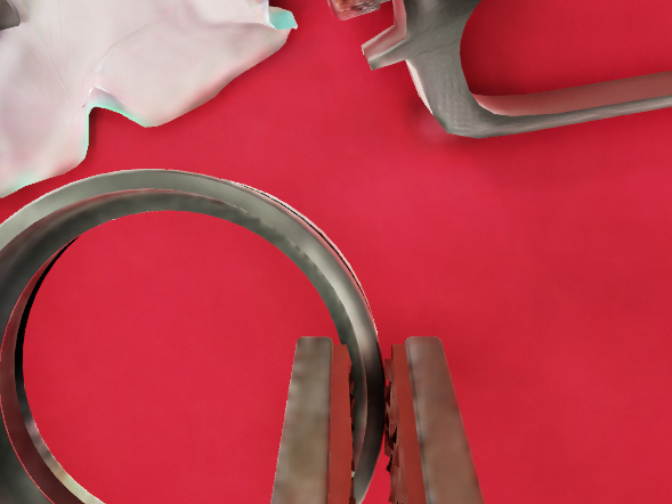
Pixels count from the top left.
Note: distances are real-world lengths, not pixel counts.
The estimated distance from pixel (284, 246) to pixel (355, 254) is 0.073 metres.
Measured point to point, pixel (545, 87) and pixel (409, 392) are 0.118 metres apart.
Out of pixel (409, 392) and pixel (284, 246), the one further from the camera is pixel (284, 246).
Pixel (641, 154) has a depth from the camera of 0.176 metres.
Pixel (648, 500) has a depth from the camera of 0.182 metres.
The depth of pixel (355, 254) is 0.179 metres.
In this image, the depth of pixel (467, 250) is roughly 0.178 metres.
